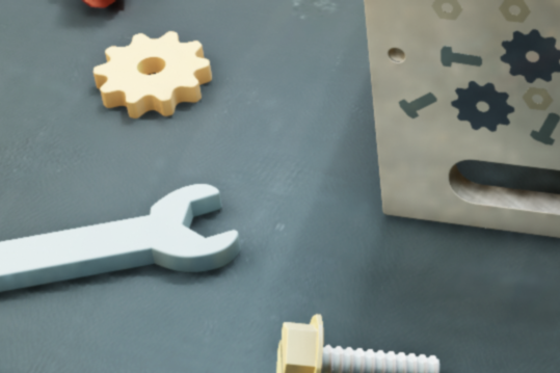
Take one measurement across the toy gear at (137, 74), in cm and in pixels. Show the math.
True size ~ 5.4 cm
Edges: (94, 78), (210, 70)
Size in pixels = sqrt((210 - 94)**2 + (78 - 70)**2) = 116 px
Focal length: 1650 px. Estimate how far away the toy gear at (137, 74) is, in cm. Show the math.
Depth = focal length * true size / size in pixels = 1650 * 5.4 / 116 = 76.8 cm
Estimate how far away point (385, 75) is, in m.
0.637
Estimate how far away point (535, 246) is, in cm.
67.1
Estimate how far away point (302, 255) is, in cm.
67.8
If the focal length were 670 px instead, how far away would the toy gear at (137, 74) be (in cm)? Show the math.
Depth = focal length * true size / size in pixels = 670 * 5.4 / 116 = 31.2 cm
